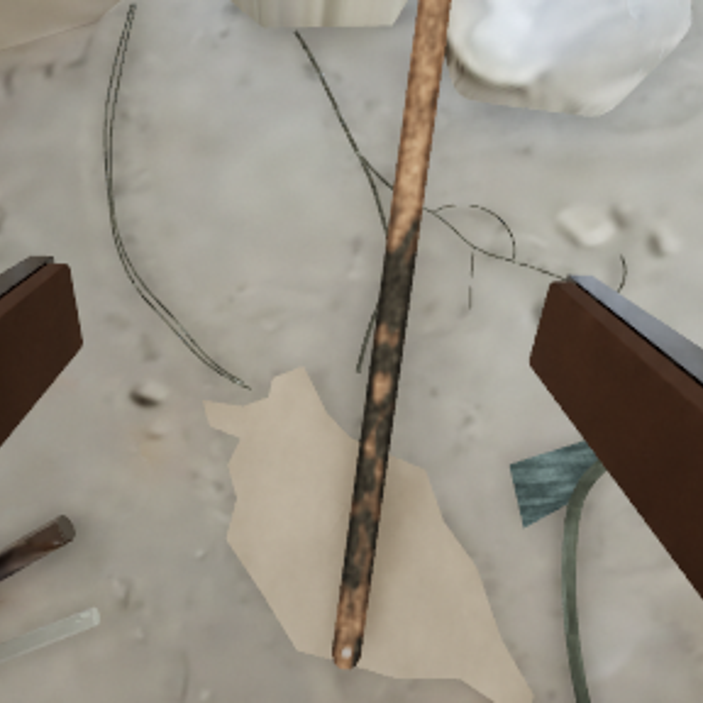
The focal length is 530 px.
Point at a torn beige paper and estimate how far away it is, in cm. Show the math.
Location: (277, 494)
Endpoints: (273, 381), (322, 656)
Apparent size = √((322 − 273)² + (656 − 381)²) = 279 px
Actual size ≈ 11.6 cm
Depth = focal length × actual size ÷ apparent size = 530 × 11.6 ÷ 279 = 22.0 cm
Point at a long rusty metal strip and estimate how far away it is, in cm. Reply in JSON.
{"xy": [401, 257], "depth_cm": 20.4}
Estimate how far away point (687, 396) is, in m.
0.053
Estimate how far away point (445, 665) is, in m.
0.219
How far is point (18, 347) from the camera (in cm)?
7.0
